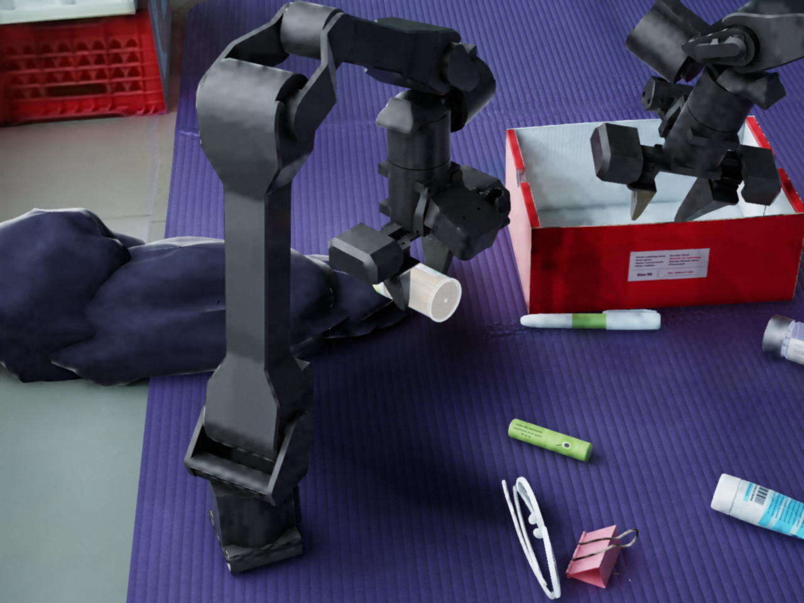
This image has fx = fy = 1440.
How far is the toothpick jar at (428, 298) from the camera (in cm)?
137.5
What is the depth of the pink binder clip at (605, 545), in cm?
123.4
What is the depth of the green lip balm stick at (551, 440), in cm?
130.4
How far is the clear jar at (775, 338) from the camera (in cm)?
136.8
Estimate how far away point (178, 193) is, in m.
1.671
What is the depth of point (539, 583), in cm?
115.4
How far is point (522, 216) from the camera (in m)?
1.459
